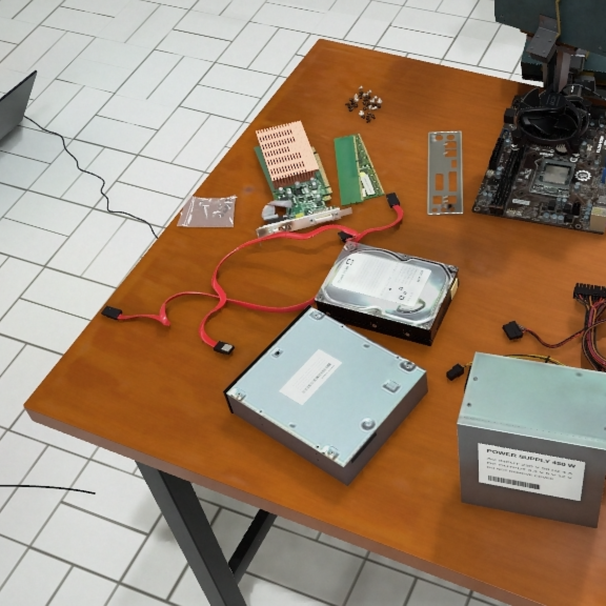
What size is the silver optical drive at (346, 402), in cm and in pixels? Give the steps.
Physical size ≈ 17.5 cm
Edges: (264, 350), (393, 432)
Apparent size = √((393 - 264)² + (432 - 350)²) = 153 px
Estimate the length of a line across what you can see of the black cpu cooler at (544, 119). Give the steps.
Physical size ≈ 8.9 cm
Edges: (515, 112), (586, 129)
Apparent size = √((586 - 515)² + (129 - 112)²) = 73 px
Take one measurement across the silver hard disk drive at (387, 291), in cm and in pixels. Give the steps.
Physical size ≈ 15.0 cm
Edges: (327, 276), (448, 307)
Apparent size = √((448 - 327)² + (307 - 276)²) = 125 px
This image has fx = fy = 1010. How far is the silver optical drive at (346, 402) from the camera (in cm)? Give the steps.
Distance from the camera = focal length · physical size / apparent size = 1010 · 17.5 / 153 = 115.5 cm
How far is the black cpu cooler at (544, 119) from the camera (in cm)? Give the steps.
Distance from the camera = focal length · physical size / apparent size = 1010 · 8.9 / 73 = 123.1 cm
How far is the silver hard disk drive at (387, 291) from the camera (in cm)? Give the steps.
Distance from the camera = focal length · physical size / apparent size = 1010 · 15.0 / 125 = 121.2 cm
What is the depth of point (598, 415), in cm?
92.6
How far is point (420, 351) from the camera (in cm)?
117.4
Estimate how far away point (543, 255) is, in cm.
125.8
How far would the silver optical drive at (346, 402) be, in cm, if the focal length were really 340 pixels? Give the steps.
Distance from the camera = focal length · physical size / apparent size = 340 · 17.5 / 153 = 38.9 cm
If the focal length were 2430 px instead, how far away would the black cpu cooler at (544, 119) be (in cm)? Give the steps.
Distance from the camera = focal length · physical size / apparent size = 2430 · 8.9 / 73 = 296.3 cm
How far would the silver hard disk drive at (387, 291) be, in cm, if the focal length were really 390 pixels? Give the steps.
Distance from the camera = focal length · physical size / apparent size = 390 · 15.0 / 125 = 46.8 cm
